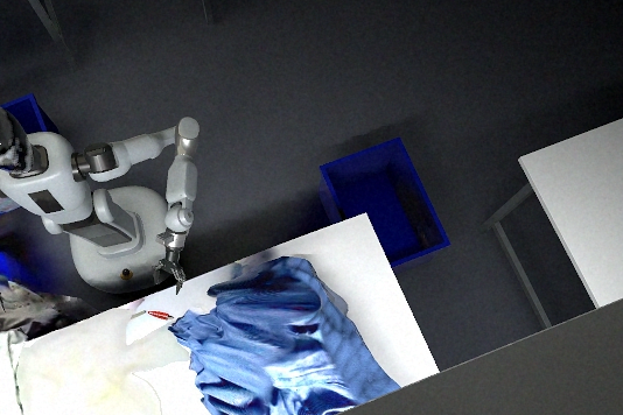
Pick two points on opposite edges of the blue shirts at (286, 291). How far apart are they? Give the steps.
Actual size ≈ 24.5 cm
Edges: (282, 315), (294, 257)
Size in the image = sqrt((294 - 282)^2 + (315 - 257)^2) = 59 px
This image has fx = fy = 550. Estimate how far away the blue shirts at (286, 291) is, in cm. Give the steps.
Distance = focal length * actual size / size in the image = 550 * 24.5 / 59 = 228.4 cm
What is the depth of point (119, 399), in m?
2.115
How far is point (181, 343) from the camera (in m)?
2.130
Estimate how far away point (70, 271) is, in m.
3.171
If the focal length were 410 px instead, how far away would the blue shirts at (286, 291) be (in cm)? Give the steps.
Distance = focal length * actual size / size in the image = 410 * 24.5 / 59 = 170.3 cm
